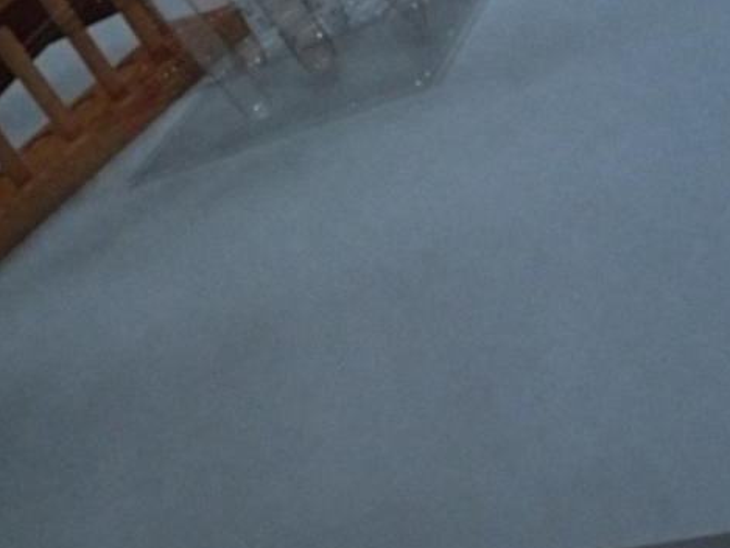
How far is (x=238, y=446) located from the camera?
289 millimetres

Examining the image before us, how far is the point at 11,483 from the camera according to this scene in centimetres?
33.8

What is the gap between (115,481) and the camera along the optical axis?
0.308m

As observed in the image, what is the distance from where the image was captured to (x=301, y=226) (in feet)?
1.202

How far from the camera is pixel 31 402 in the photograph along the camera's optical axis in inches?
14.69

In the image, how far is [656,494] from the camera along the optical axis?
0.680 feet

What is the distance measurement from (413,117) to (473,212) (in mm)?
79

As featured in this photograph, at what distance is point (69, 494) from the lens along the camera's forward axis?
0.316m

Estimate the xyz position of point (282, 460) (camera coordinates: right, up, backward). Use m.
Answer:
(-0.019, -0.041, -0.275)

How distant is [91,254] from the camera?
1.470ft

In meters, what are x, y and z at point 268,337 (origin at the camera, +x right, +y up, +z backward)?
(-0.026, -0.017, -0.323)

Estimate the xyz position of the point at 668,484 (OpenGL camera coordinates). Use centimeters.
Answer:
(5.0, -3.4, -20.7)

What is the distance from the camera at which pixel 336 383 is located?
28.7 centimetres
